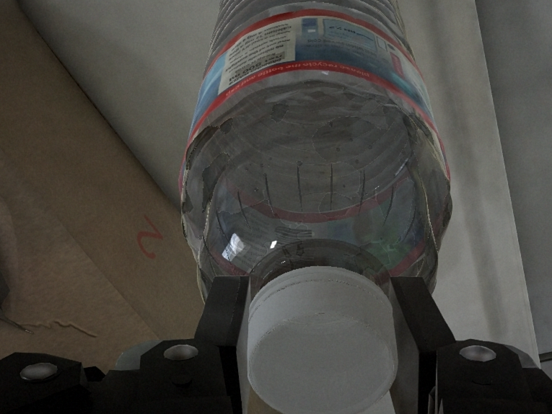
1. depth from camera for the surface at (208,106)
18.9 cm.
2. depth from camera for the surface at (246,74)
18.7 cm.
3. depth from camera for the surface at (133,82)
33.3 cm.
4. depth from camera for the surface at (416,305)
14.1 cm.
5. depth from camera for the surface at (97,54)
32.8 cm.
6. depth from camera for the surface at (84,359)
30.8 cm.
